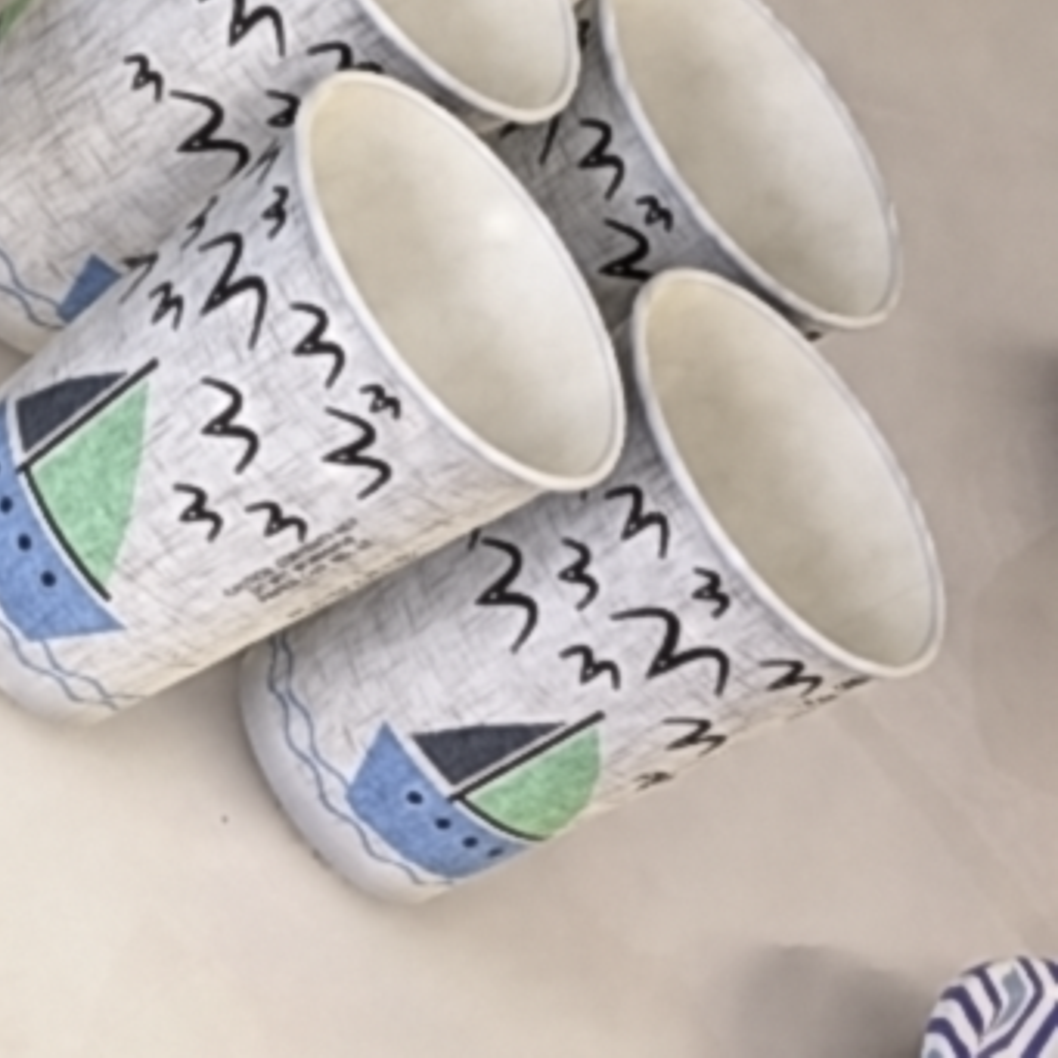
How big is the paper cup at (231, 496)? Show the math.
Actual span ≈ 13.3 cm
Opposite edges: (18, 701), (536, 205)
Span in the image = √((536 − 18)² + (701 − 205)²) = 717 px
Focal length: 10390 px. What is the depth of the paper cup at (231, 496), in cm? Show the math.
Distance from the camera = focal length × actual span / span in the image = 10390 × 13.3 / 717 = 192.7 cm
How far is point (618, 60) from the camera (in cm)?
199.2
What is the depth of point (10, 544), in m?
1.907
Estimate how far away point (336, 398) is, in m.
1.863
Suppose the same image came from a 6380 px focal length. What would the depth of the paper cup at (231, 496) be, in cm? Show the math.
Distance from the camera = focal length × actual span / span in the image = 6380 × 13.3 / 717 = 118.3 cm
